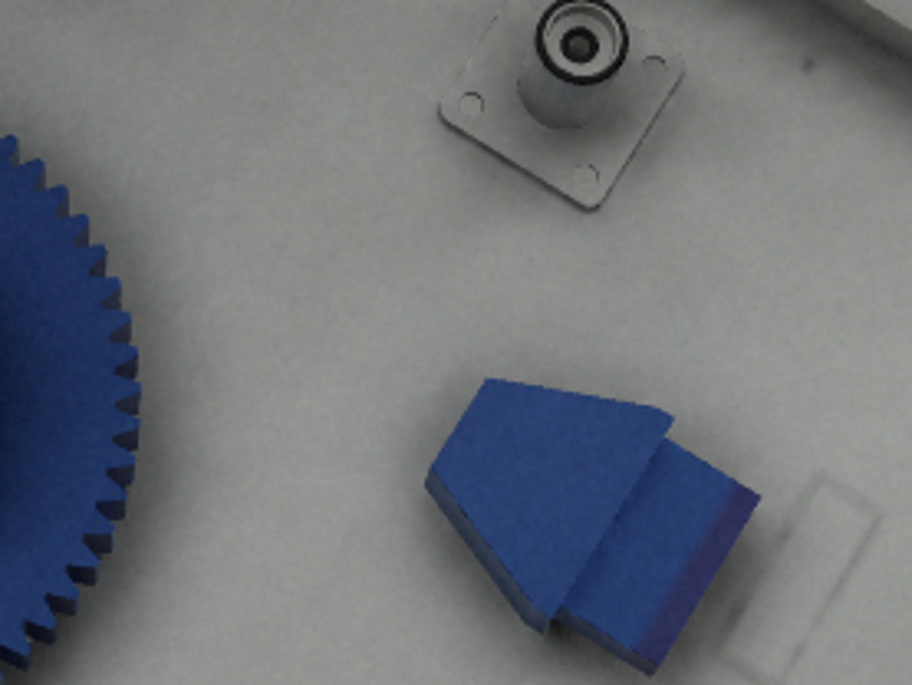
Can you estimate how wide the blue block at pixel (633, 558) actually is? Answer: 2.6 centimetres
